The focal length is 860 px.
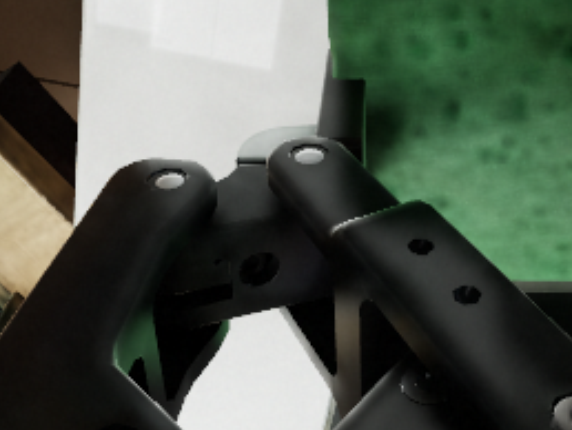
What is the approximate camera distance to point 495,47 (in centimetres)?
13.8

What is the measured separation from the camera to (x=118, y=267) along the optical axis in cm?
10.1

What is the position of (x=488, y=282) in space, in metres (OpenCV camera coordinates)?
(0.021, 0.007, 0.088)

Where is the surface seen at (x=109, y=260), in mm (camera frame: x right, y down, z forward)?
(-20, 5, 102)

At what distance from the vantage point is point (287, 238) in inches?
4.69

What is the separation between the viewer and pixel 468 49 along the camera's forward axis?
139mm

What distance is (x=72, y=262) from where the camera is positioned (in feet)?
0.336

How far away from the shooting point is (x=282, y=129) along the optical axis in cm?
13.6

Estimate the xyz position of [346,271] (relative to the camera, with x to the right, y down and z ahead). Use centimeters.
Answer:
(0.7, 0.6, 10.0)

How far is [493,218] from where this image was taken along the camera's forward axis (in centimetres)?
15.8

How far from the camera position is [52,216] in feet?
1.726

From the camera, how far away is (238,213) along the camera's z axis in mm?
118
